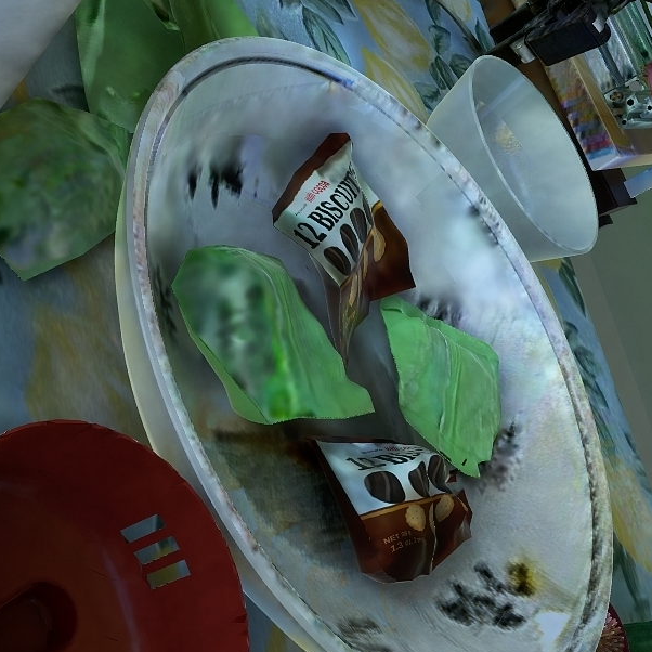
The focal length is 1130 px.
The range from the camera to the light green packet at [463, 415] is 58.9 cm.
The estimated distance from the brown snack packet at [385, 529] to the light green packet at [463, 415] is 10.5 cm.
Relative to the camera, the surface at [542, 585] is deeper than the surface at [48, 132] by 9.2 cm.
